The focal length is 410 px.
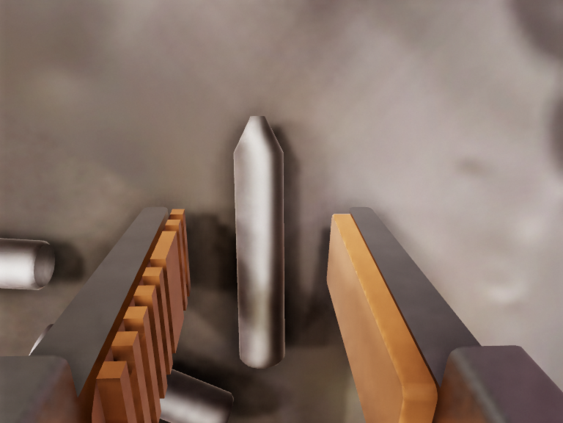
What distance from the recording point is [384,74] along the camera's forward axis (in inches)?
2.90

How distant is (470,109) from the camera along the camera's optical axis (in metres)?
0.076

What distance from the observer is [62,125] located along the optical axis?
0.234ft

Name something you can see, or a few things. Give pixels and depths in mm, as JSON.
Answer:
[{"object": "pointed pin", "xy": [262, 244], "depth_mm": 69}]

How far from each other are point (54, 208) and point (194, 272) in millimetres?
27

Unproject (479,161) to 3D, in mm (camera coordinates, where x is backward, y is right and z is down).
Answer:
(-78, 37, -9)

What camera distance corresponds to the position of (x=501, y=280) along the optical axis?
0.082 meters

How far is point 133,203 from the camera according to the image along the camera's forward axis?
0.245 feet

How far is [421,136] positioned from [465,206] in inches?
0.64

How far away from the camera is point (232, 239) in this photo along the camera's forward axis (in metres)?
0.077

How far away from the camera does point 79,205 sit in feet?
0.243

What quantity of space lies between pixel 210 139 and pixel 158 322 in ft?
0.116

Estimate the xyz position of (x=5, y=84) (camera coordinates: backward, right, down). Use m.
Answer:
(-0.070, -0.047, -0.021)

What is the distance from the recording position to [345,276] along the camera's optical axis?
0.198 feet
